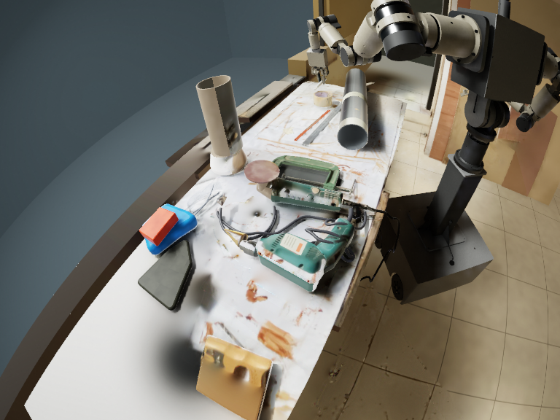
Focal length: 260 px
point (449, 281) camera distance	1048 mm
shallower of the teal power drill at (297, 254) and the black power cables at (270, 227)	the teal power drill
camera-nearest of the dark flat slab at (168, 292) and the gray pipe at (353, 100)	the dark flat slab
